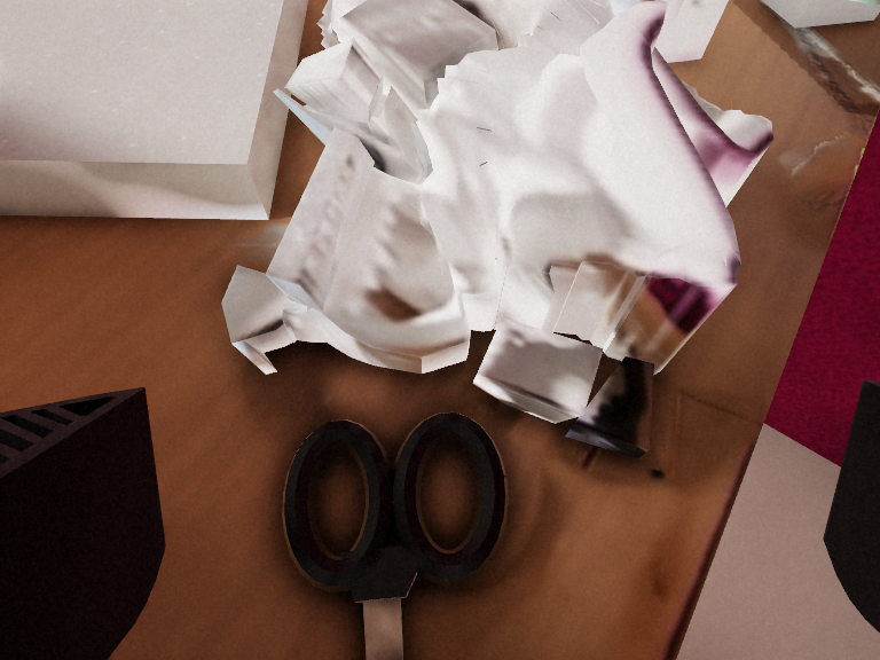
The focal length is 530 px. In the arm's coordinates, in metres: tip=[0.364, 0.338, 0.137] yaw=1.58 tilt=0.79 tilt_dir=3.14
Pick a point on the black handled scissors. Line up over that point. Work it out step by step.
Black handled scissors: pixel (387, 513)
Spot straight below the gripper: (460, 517)
Gap right in the image ≈ -0.020 m
Gap up in the image ≈ -0.001 m
Image right, in the arm's axes = (cos(yaw), sin(yaw)) = (cos(1.58), sin(1.58)) = (-0.009, 1.000)
Image up, in the arm's axes = (-sin(yaw), cos(yaw)) = (-1.000, -0.009)
Move = gap right × image right + gap up × image up = -0.020 × (-0.009, 1.000) + (-0.001) × (-1.000, -0.009) = (0.001, -0.020) m
Goal = tip + move = (0.364, 0.338) + (0.001, -0.020) = (0.365, 0.318) m
Length of the move = √(0.001² + (-0.020)²) = 0.02002 m
Lined up to begin with (within 0.02 m)? 0.02002 ≥ 0.02, so no
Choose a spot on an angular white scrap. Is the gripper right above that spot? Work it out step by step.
Angular white scrap: pixel (314, 230)
Spot straight below the gripper: (460, 517)
Gap right in the image ≈ -0.045 m
Gap up in the image ≈ 0.079 m
Image right, in the arm's axes = (cos(yaw), sin(yaw)) = (cos(1.58), sin(1.58)) = (-0.009, 1.000)
Image up, in the arm's axes = (-sin(yaw), cos(yaw)) = (-1.000, -0.009)
Move = gap right × image right + gap up × image up = -0.045 × (-0.009, 1.000) + 0.079 × (-1.000, -0.009) = (-0.079, -0.046) m
Goal = tip + move = (0.364, 0.338) + (-0.079, -0.046) = (0.285, 0.292) m
Length of the move = √((-0.079)² + (-0.046)²) = 0.091 m
Lined up (within 0.02 m)? 0.091 ≥ 0.02, so no
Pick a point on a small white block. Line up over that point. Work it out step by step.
Small white block: pixel (520, 358)
Spot straight below the gripper: (460, 517)
Gap right in the image ≈ 0.018 m
Gap up in the image ≈ 0.043 m
Image right, in the arm's axes = (cos(yaw), sin(yaw)) = (cos(1.58), sin(1.58)) = (-0.009, 1.000)
Image up, in the arm's axes = (-sin(yaw), cos(yaw)) = (-1.000, -0.009)
Move = gap right × image right + gap up × image up = 0.018 × (-0.009, 1.000) + 0.043 × (-1.000, -0.009) = (-0.043, 0.018) m
Goal = tip + move = (0.364, 0.338) + (-0.043, 0.018) = (0.321, 0.356) m
Length of the move = √((-0.043)² + 0.018²) = 0.047 m
Lined up to begin with (within 0.02 m)? 0.047 ≥ 0.02, so no
